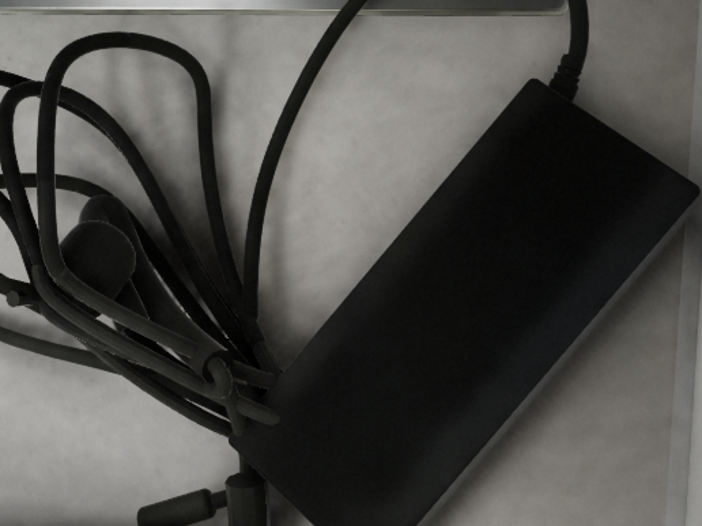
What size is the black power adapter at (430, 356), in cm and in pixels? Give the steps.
True span ≈ 16.6 cm
Edge pixels: (299, 511), (621, 134)
Span in the image = √((621 − 299)² + (511 − 134)²) = 496 px
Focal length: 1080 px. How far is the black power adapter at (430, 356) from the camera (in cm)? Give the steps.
Distance from the camera = focal length × true span / span in the image = 1080 × 16.6 / 496 = 36.1 cm
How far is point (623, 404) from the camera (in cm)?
36.6
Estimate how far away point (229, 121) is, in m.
0.440
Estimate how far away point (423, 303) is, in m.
0.369
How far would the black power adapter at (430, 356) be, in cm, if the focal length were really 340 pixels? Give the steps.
Distance from the camera = focal length × true span / span in the image = 340 × 16.6 / 496 = 11.4 cm
